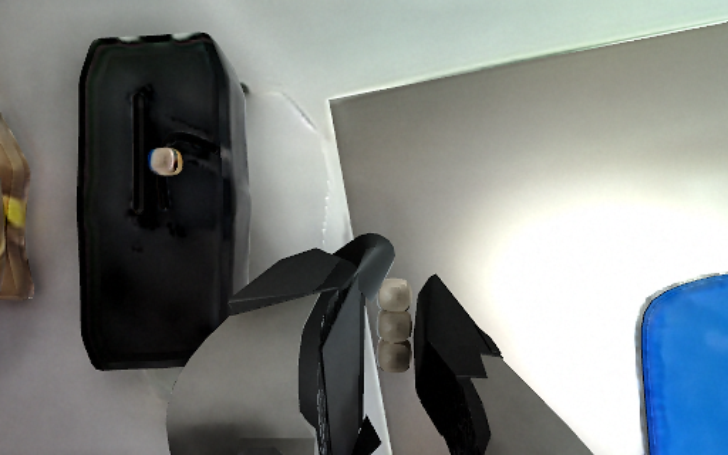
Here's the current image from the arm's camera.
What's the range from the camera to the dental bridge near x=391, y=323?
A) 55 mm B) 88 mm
B)
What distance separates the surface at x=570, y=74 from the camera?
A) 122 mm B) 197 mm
A)
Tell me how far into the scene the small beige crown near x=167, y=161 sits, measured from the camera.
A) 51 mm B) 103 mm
B)
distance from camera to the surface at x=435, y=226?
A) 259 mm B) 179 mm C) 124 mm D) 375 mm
C)
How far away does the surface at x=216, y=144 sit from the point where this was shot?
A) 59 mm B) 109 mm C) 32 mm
B)
